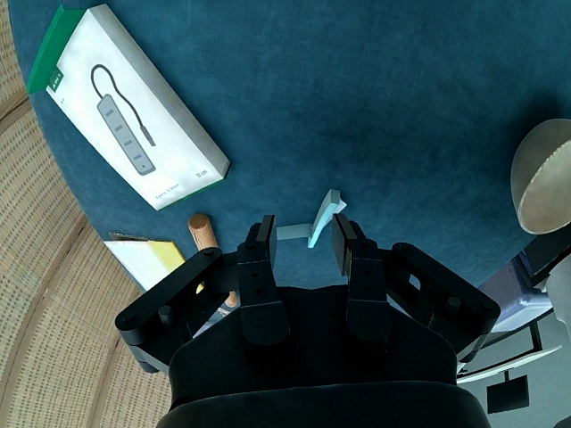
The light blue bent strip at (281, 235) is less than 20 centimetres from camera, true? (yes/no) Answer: no
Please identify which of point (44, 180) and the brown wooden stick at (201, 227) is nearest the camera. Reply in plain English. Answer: Between point (44, 180) and the brown wooden stick at (201, 227), the lens is nearest to the brown wooden stick at (201, 227).
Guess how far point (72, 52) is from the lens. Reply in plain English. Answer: Seen from the camera, point (72, 52) lies at a depth of 12.7 centimetres.
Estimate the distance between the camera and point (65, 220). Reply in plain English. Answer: From the lens, point (65, 220) is about 61.5 centimetres away.
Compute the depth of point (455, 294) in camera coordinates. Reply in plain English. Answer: Judging by eye, point (455, 294) is 7.3 centimetres from the camera.
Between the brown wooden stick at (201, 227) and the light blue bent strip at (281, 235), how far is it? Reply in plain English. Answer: Measured in 3D, the distance from the light blue bent strip at (281, 235) to the brown wooden stick at (201, 227) is 9.2 centimetres.
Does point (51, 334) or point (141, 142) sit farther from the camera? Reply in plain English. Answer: Between point (51, 334) and point (141, 142), the greater distance from the camera belongs to point (51, 334).
